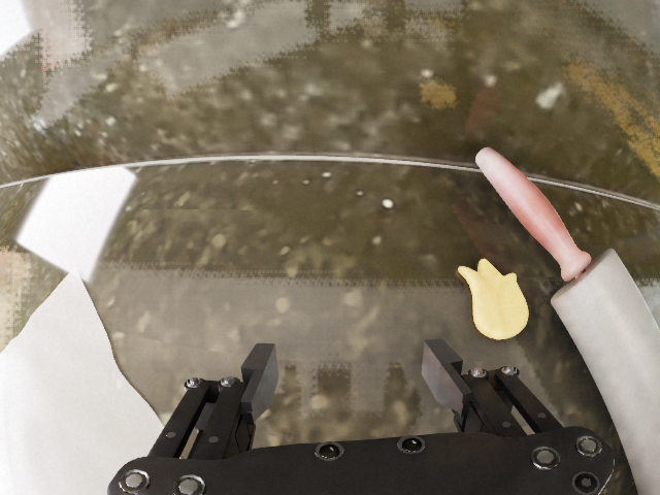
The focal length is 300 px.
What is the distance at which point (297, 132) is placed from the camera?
18.0cm

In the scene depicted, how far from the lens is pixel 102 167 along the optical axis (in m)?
0.20

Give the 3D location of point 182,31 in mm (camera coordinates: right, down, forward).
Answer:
(-79, -115, 115)

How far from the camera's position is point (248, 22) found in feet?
0.38

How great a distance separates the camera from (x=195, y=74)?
140 millimetres

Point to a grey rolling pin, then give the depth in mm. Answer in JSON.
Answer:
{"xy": [581, 303], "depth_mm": 108}

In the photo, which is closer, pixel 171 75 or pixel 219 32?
pixel 219 32

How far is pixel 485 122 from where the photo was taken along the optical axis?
6.20 inches

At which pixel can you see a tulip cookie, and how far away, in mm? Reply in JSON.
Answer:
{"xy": [500, 316], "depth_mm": 136}

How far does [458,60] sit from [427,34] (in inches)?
0.90

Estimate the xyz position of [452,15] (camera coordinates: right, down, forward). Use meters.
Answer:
(0.059, -0.112, 0.104)

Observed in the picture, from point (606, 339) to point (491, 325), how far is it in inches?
2.59

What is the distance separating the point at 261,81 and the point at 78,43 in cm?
12.9

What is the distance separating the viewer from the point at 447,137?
173 mm

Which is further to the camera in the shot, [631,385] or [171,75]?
[171,75]

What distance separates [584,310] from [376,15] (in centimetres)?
17.7

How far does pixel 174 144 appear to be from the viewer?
188mm

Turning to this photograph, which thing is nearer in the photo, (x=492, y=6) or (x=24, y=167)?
(x=492, y=6)

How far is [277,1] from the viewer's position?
0.10 m
